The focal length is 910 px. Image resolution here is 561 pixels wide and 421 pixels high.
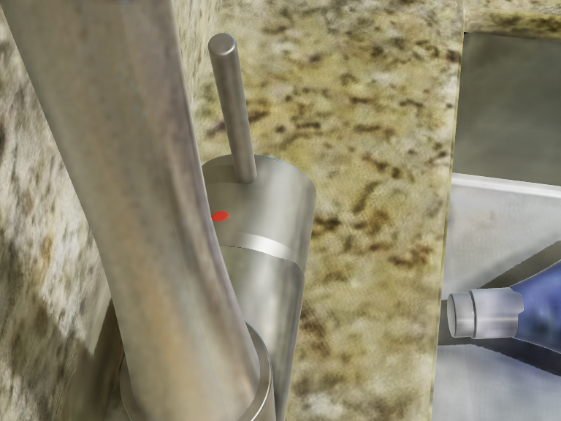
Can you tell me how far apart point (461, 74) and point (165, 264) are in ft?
1.223

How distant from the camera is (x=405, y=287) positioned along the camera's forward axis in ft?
1.270

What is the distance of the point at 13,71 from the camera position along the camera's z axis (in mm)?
232

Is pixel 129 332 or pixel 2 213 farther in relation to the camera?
pixel 2 213

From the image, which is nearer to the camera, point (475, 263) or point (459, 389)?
point (459, 389)

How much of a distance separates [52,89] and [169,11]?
0.020 metres

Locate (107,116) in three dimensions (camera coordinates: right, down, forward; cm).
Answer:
(-2.5, -1.4, 13.4)

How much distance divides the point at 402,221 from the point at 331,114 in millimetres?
67

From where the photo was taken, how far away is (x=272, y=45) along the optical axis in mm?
461

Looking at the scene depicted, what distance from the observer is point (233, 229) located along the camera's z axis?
0.307 m

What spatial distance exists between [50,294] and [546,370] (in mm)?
343

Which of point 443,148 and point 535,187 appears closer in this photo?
point 443,148

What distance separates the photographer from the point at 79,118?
13.5 centimetres

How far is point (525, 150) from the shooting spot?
1.850 ft

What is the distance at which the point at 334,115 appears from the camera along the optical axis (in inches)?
17.19

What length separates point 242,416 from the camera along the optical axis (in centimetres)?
24.4

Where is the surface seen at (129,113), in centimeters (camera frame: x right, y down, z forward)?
(-2.2, -1.4, 13.5)
